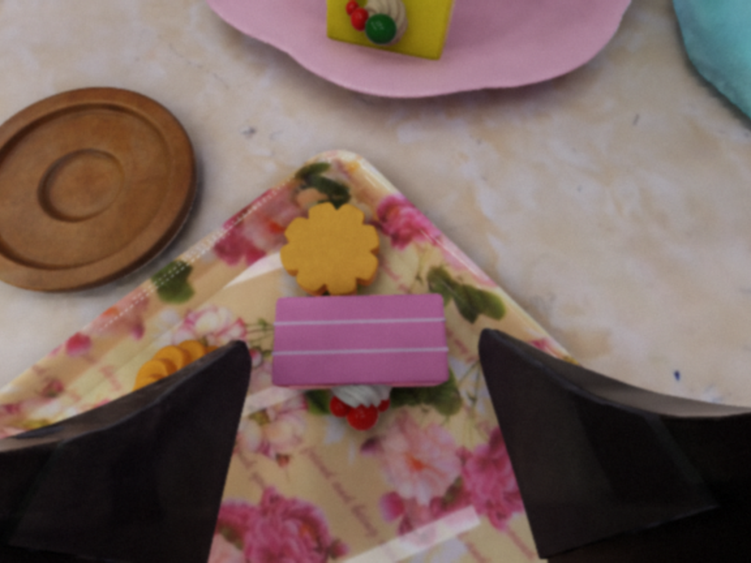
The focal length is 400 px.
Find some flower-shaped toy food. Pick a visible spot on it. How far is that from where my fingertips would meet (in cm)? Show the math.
Where the fingertips would meet: pixel (362, 330), depth ≈ 14.1 cm
Flower-shaped toy food: pixel (335, 248), depth ≈ 17.8 cm
Forward = object depth − fingertip depth = 17.8 − 14.1 = 3.7 cm
Right of the fingertips ≈ -1.3 cm
Down from the fingertips ≈ -3.2 cm
Distance = √(forward² + right² + down²) = √(3.7² + (-1.3)² + (-3.2)²) = 5.1 cm
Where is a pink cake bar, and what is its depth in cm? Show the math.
Pixel: (364, 334)
Opposite edges: (272, 365), (448, 360)
Span in the image = √((448 − 272)² + (365 − 360)²) = 176 px
True span ≈ 6.3 cm
Depth = focal length × true span / span in the image = 400 × 6.3 / 176 = 14.3 cm
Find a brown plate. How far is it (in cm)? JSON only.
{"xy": [74, 172], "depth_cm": 19.8}
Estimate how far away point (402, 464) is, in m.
0.160
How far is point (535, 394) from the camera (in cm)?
10.1
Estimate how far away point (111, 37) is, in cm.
23.3
